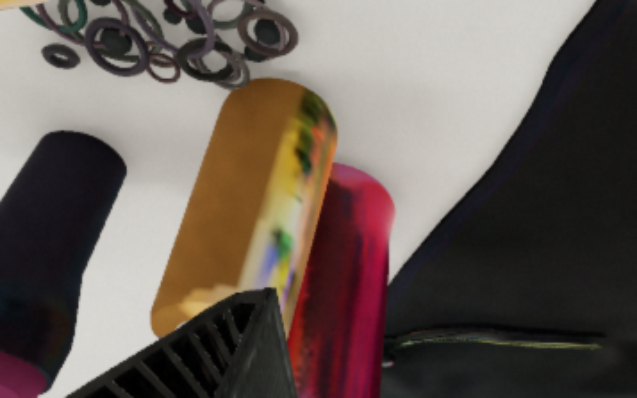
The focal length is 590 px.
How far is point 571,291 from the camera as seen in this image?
0.344m

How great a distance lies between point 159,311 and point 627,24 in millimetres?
192

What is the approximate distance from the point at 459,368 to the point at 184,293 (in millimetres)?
299

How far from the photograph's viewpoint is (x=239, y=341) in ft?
0.264

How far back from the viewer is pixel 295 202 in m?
0.224

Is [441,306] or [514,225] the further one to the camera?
[441,306]

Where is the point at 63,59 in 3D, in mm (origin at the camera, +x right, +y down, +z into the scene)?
(-96, -54, 265)

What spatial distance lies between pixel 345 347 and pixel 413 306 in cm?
15.3

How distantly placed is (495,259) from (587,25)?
15.7 centimetres

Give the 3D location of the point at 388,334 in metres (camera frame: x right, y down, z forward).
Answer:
(0.050, 0.095, 0.408)

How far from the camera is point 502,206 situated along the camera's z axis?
0.970 ft

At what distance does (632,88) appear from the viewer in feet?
0.746

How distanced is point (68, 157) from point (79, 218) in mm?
30

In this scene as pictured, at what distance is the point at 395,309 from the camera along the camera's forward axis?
38.2 centimetres

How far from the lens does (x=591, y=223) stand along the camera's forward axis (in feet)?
0.966

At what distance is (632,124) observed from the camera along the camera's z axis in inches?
9.50

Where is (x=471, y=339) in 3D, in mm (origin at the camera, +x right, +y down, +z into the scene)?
(105, 97, 389)

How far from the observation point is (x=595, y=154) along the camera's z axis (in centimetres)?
25.8

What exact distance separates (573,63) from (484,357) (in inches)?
10.33
